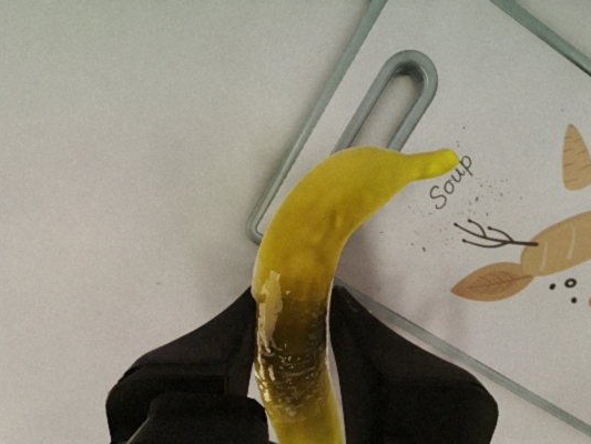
Looking at this photo, what's the depth of the yellow banana at [288, 373] in inches? 3.7 inches or so.
delta depth the spot at [507, 404] vs the spot at [452, 282] in inches? It's 1.2 inches deeper.
Which object, the spot at [495, 372] or the spot at [464, 0], has more distance to the camera? The spot at [495, 372] lies farther out.
how far away is the spot at [349, 423] from the camera in this shot
Report lengths in inches. About 2.8 inches from the camera.
Is the separation between the spot at [23, 97] and the camera under 3 inches? No
How far away from the viewer does the spot at [129, 40] sit in inches? Roughly 6.4 inches.
